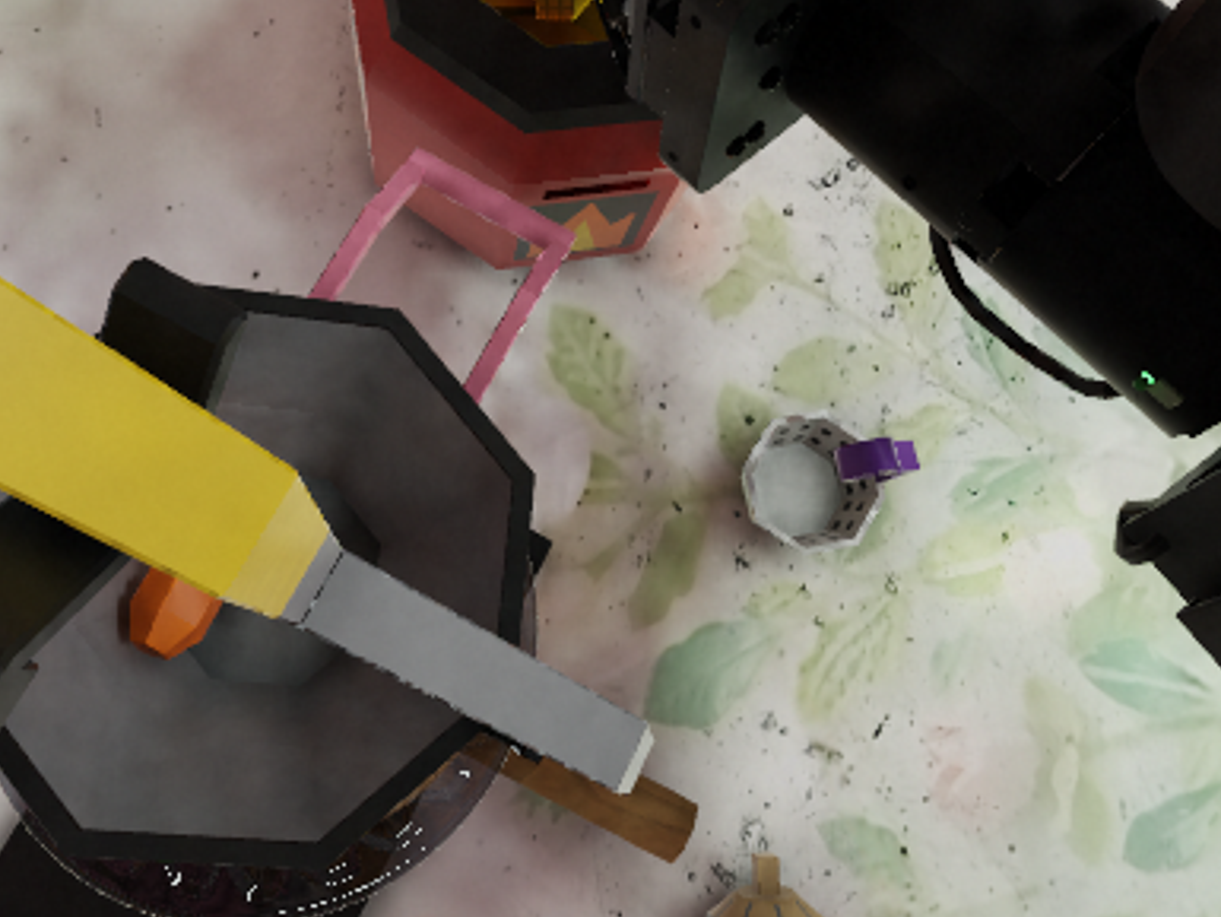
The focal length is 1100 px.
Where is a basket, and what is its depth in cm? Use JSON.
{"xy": [832, 464], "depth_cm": 40.2}
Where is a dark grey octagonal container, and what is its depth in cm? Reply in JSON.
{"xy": [413, 569], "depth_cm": 19.3}
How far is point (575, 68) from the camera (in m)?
0.316
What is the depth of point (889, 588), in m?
0.397
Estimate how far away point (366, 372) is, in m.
0.187
